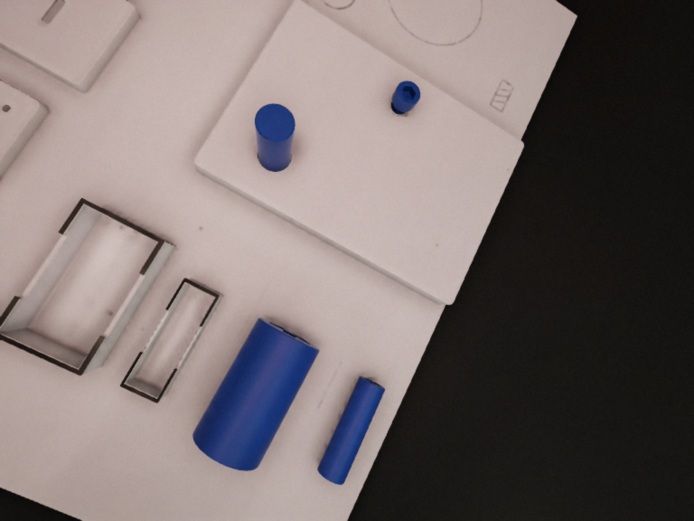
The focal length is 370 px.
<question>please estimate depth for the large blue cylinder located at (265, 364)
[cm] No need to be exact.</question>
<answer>It's roughly 16 centimetres from the lens.</answer>
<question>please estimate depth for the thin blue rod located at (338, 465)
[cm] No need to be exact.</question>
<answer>It's roughly 18 centimetres from the lens.</answer>
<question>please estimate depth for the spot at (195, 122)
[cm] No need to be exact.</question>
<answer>It's roughly 20 centimetres from the lens.</answer>
